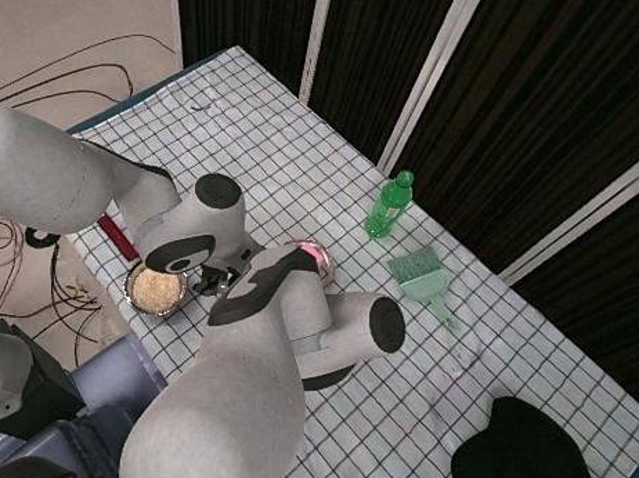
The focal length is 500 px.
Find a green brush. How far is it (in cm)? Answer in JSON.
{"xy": [430, 289], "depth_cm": 110.1}
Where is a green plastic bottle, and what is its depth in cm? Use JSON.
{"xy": [379, 227], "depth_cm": 111.8}
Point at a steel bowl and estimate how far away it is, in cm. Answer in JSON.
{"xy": [141, 265], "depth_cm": 107.6}
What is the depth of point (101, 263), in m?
1.109
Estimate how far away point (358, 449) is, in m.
0.936
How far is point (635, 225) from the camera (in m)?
1.065
